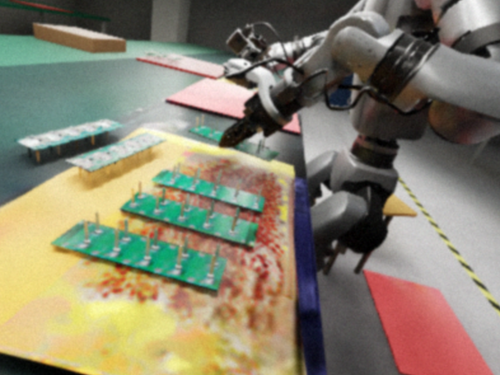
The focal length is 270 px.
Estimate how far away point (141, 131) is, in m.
0.524
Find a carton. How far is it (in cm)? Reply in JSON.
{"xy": [76, 36], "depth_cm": 116.5}
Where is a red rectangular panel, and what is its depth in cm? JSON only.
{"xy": [425, 331], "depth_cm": 112.9}
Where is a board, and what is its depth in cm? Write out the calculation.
Location: (206, 186)
Edges: (161, 170), (264, 199)
Size in pixels = sqrt((264 - 161)^2 + (199 - 170)^2) = 107 px
True size ≈ 15.5 cm
Depth = focal length * true size / size in pixels = 270 * 15.5 / 107 = 39.1 cm
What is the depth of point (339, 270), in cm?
136.0
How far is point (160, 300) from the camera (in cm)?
21.1
